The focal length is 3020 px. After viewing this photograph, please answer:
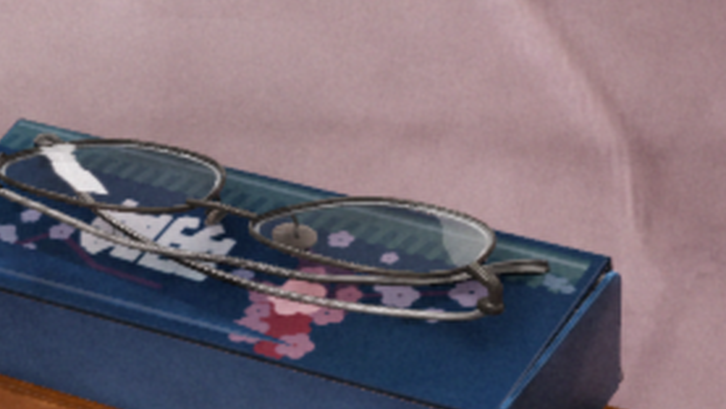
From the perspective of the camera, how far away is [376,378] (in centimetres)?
64.7

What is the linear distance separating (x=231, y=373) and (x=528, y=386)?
71 millimetres

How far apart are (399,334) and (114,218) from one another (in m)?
0.081

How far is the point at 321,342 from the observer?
2.162ft

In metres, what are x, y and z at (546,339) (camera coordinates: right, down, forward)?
(0.039, 0.029, 0.648)

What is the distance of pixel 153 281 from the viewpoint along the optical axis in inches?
26.93

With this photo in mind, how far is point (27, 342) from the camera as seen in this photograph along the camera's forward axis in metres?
0.702

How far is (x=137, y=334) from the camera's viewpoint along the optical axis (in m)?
0.679

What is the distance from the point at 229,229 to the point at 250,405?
0.147ft

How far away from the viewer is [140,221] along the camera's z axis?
0.702 meters

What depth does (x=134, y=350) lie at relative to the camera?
0.683 metres

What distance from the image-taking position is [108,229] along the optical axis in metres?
0.701

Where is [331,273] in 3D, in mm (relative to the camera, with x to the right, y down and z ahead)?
(-7, 16, 676)

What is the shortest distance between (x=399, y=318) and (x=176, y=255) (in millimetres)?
56
